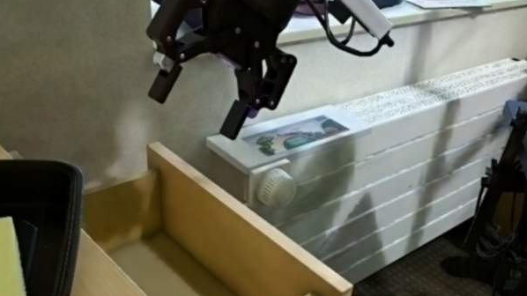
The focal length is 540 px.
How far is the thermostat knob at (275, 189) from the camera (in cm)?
90.5
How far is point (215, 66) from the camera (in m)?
0.890
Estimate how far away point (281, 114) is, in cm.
105.0
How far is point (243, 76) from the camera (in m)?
0.529
